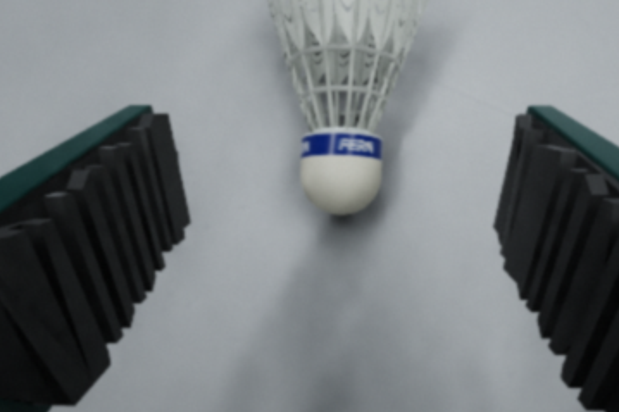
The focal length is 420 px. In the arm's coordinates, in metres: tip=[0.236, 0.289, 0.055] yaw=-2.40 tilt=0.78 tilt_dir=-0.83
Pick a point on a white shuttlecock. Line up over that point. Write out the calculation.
White shuttlecock: pixel (337, 185)
Where the gripper would land: (341, 238)
Offset right in the picture ≈ 0.000 m
Offset up in the picture ≈ 0.011 m
Picture right, in the arm's axes = (cos(yaw), sin(yaw)) = (cos(-2.40), sin(-2.40)) = (-0.737, -0.675)
Picture up, in the arm's axes = (-sin(yaw), cos(yaw)) = (0.675, -0.737)
Move = offset right * picture right + offset up * picture up = 0.000 * (-0.737, -0.675) + 0.011 * (0.675, -0.737) = (0.007, -0.008) m
Target = tip + move = (0.236, 0.289) + (0.007, -0.008) = (0.243, 0.281) m
Length of the move = sqrt(0.007^2 + (-0.008)^2) = 0.011 m
Lined up already (within 0.02 m)? 0.011 < 0.02, so yes
